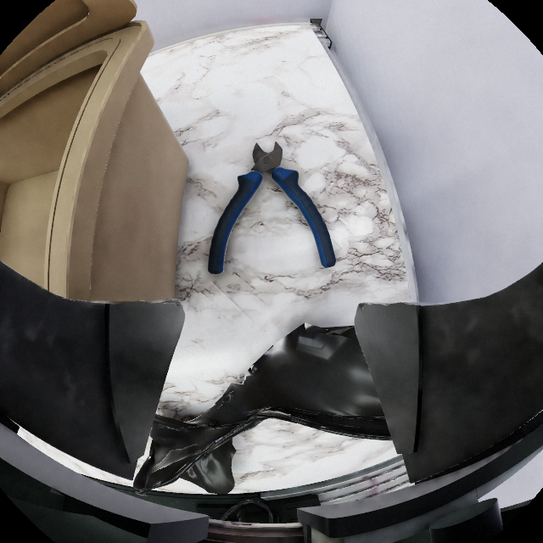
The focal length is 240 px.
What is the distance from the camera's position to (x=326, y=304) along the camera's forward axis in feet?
0.808

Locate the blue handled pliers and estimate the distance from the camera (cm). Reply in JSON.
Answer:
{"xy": [263, 164], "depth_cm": 23.2}

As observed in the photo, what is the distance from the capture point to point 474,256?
177mm

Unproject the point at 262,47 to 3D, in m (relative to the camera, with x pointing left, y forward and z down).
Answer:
(0.013, 0.242, -0.328)

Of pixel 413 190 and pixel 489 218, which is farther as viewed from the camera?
pixel 413 190

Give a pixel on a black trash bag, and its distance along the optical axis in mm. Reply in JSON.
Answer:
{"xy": [320, 358], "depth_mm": 186}

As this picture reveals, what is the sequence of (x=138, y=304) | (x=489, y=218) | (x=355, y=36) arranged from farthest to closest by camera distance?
1. (x=355, y=36)
2. (x=489, y=218)
3. (x=138, y=304)

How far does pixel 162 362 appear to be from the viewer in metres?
0.084

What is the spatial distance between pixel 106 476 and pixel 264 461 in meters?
0.317

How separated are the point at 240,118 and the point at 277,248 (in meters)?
0.164

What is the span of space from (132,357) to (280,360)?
0.570 feet

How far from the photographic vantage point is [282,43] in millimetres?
242

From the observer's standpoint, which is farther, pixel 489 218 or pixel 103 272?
pixel 489 218

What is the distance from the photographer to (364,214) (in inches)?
9.68

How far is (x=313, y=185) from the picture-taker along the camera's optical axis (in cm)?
24.5

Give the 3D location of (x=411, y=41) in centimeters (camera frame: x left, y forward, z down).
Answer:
(-14.9, 13.7, -24.4)

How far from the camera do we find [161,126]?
0.155 metres

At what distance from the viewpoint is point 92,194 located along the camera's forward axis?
0.077 meters

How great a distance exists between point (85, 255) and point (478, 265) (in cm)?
29.7
